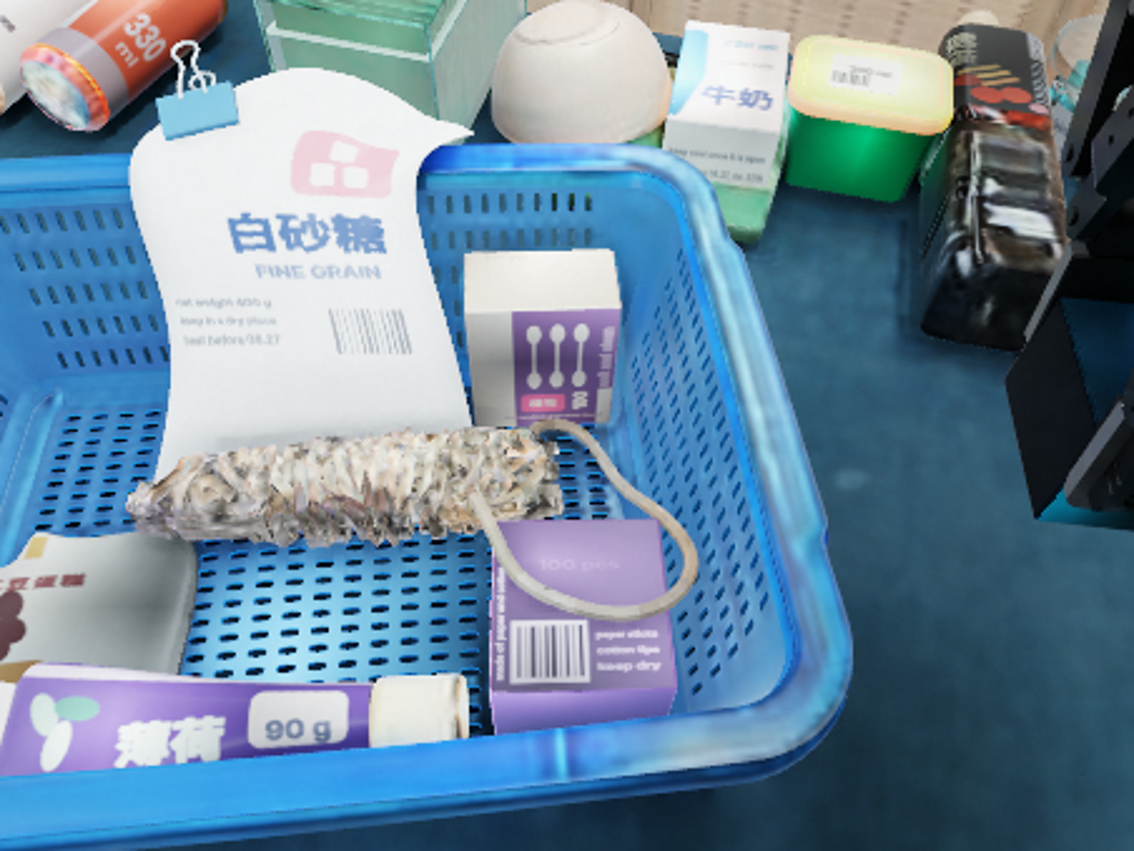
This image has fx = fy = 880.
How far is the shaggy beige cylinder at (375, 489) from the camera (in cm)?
35.2
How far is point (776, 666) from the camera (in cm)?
26.7
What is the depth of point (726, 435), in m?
0.317
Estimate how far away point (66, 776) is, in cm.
22.6
